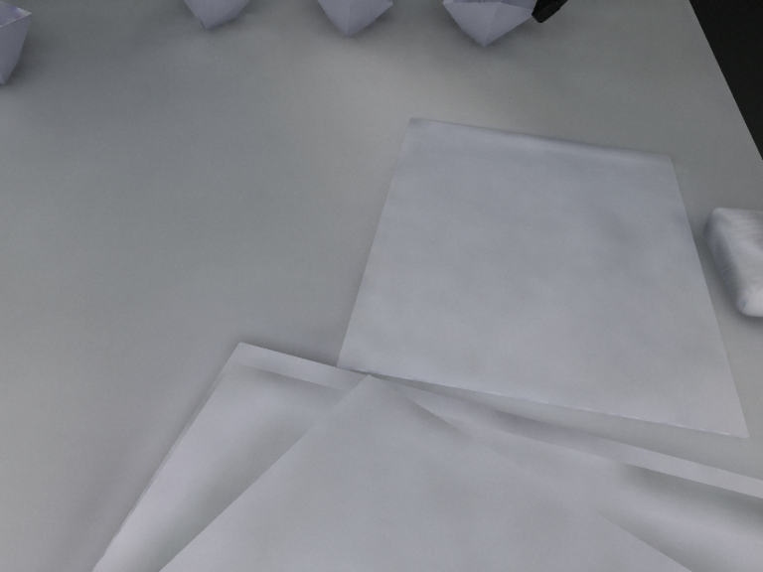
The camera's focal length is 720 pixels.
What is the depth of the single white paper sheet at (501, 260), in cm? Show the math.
True size ~ 21.8 cm
Edges: (374, 238), (710, 297)
Size in pixels = sqrt((710 - 374)**2 + (297 - 238)**2) = 341 px
Distance from the camera = focal length * true size / size in pixels = 720 * 21.8 / 341 = 46.0 cm
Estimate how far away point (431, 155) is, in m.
0.569
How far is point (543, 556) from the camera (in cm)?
31.0
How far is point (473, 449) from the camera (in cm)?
35.1
